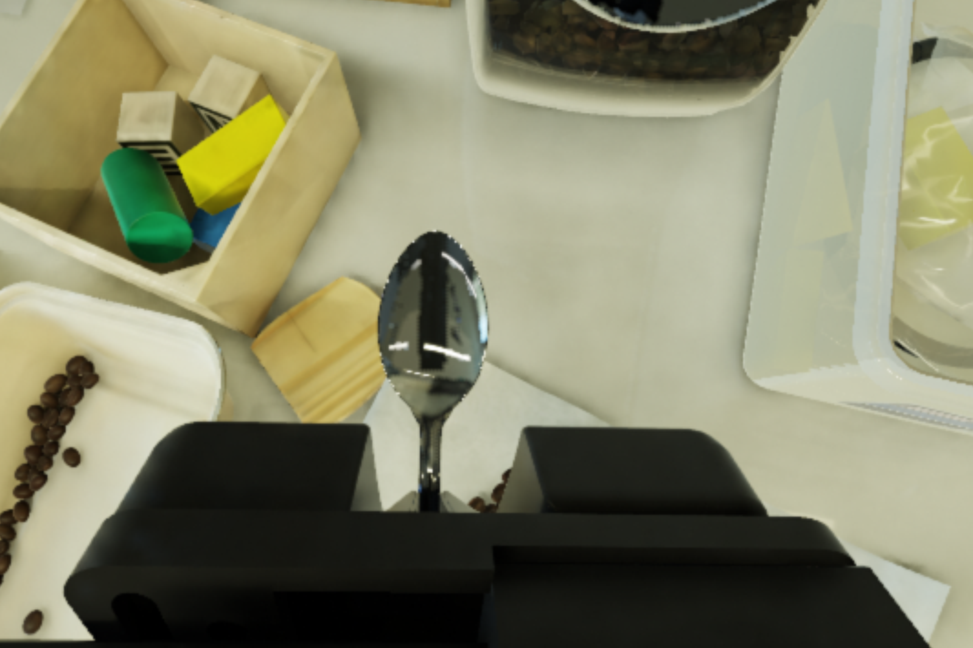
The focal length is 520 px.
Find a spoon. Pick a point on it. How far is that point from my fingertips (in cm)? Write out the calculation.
Where the fingertips would meet: pixel (427, 503), depth ≈ 16.1 cm
Spoon: pixel (435, 267), depth ≈ 15.8 cm
Forward = object depth - fingertip depth = 15.8 - 16.1 = -0.3 cm
Right of the fingertips ≈ 0.2 cm
Down from the fingertips ≈ -7.2 cm
Total distance = √(forward² + right² + down²) = √((-0.3)² + 0.2² + (-7.2)²) = 7.2 cm
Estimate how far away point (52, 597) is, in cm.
24.7
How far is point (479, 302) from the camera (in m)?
0.16
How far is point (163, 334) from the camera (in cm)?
21.9
